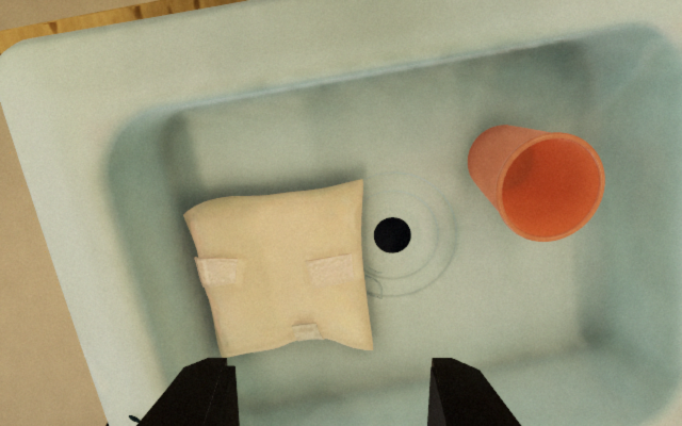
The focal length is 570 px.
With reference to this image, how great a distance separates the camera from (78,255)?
0.195 metres

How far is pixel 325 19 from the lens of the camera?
17.9cm

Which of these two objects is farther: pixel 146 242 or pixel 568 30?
pixel 146 242

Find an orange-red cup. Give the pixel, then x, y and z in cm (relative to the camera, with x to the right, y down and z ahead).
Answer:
(558, 168), at (9.0, -1.8, 23.5)

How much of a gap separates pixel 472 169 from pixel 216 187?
11.2 centimetres

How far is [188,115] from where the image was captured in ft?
0.785

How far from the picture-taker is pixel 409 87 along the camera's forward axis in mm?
246

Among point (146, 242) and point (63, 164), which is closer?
point (63, 164)

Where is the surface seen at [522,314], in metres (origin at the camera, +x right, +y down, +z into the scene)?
(0.091, 0.051, 0.284)

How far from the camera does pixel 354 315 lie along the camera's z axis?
0.258 meters

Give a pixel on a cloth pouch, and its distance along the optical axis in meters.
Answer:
(290, 284), 0.249 meters

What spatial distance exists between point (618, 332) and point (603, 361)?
1.6 cm

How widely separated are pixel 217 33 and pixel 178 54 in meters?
0.014

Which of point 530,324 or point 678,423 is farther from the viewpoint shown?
point 530,324

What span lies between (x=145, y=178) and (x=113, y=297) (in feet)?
0.159

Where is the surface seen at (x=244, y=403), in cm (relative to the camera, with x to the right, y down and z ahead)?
(-4.8, 9.5, 28.3)

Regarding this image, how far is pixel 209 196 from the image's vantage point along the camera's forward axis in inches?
9.93

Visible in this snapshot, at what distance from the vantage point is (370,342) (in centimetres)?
27.0

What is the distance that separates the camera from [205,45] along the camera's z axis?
17.8 cm
